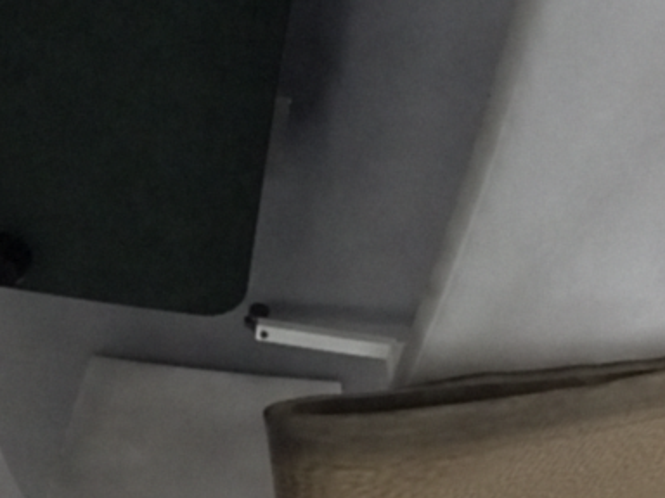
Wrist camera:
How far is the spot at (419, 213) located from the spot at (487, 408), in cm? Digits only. 95.4
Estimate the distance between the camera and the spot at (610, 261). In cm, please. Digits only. 6.8
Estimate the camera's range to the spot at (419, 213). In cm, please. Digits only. 101.4
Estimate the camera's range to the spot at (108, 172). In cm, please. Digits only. 57.1
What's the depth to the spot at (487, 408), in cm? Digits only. 7.4
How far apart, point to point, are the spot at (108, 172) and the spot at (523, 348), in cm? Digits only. 57.3
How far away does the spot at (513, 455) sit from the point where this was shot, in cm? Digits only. 8.5
